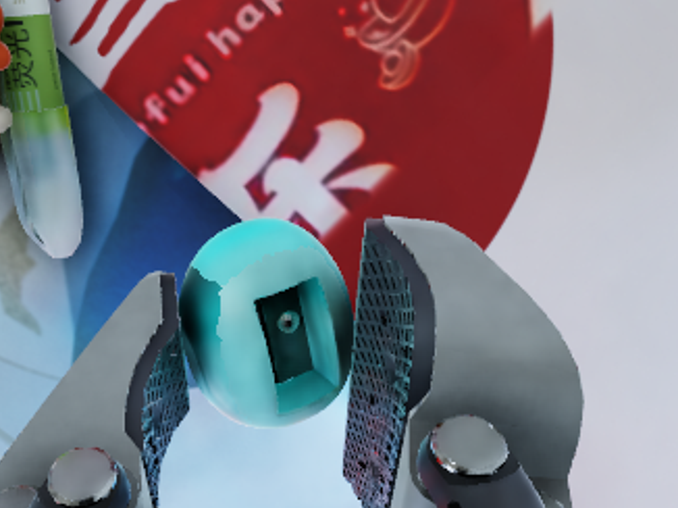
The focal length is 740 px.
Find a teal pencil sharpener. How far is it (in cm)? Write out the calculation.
Location: (267, 375)
Endpoints: (234, 225), (299, 422)
Apparent size = √((299 − 234)² + (422 − 225)²) = 207 px
Physical size ≈ 3.4 cm
Distance = focal length × physical size ÷ apparent size = 740 × 3.4 ÷ 207 = 12.2 cm
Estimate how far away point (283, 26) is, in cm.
22.6
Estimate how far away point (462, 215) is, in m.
0.253
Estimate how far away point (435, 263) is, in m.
0.091
